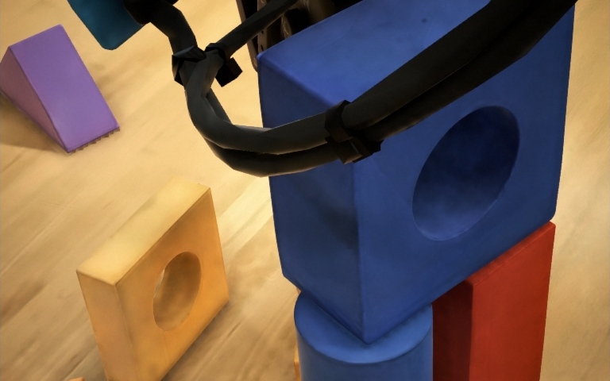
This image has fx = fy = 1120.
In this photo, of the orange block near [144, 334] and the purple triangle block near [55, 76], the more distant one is the purple triangle block.
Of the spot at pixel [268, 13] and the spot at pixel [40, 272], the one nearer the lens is the spot at pixel [268, 13].
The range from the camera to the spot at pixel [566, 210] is 61.4 centimetres.
